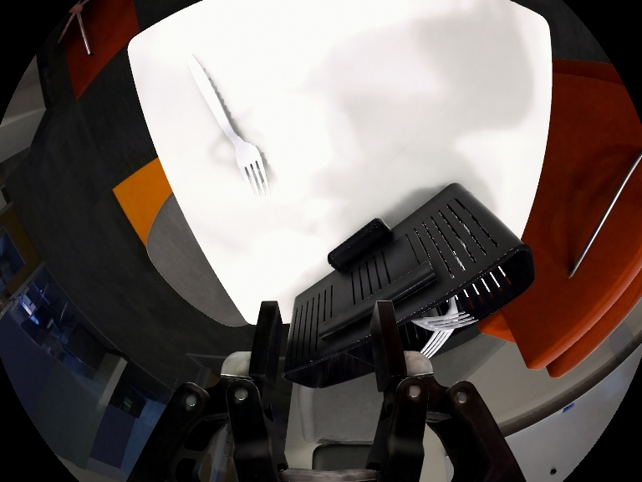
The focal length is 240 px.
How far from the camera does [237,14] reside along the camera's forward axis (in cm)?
12.7

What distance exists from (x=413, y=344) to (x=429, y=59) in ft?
0.848

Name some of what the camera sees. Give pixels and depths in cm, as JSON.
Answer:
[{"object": "white fork", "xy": [420, 321], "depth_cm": 15.3}]

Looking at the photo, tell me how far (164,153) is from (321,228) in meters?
0.193

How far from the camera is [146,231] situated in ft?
3.597

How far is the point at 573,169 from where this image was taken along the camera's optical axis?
0.973 feet

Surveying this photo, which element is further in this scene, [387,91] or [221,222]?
[221,222]

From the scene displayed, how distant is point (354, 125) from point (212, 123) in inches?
5.18

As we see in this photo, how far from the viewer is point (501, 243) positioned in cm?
12.8

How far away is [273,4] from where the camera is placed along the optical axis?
123 millimetres

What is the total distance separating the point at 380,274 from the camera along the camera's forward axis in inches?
8.28

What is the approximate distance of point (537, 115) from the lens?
0.150m

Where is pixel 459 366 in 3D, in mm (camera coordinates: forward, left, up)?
(804, -606, -547)

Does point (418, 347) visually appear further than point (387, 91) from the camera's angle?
Yes

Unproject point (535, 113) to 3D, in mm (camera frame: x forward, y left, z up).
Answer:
(149, -229, 136)

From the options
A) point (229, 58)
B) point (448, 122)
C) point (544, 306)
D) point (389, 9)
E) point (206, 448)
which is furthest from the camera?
point (544, 306)

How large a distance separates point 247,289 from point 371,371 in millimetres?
194

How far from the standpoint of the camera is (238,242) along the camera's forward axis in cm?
26.4
